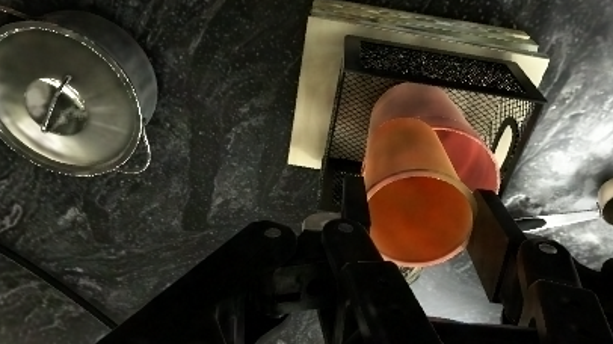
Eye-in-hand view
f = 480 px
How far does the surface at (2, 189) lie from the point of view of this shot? 47.1cm
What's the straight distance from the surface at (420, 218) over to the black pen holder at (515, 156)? 11.8cm
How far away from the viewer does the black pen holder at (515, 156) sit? 27.7cm
